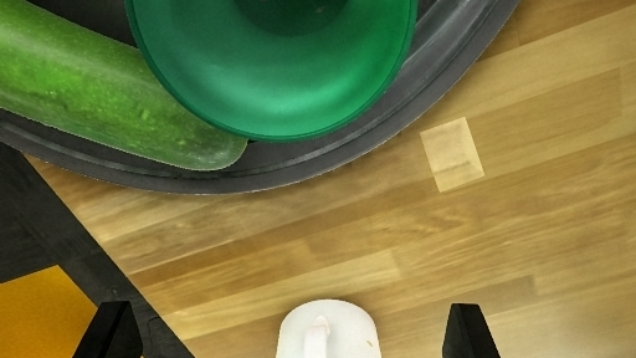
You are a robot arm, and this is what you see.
* **pixel (513, 127) camera range:** 23 cm
* **viewer distance to pixel (263, 180):** 23 cm
* **measured depth of pixel (580, 348):** 32 cm
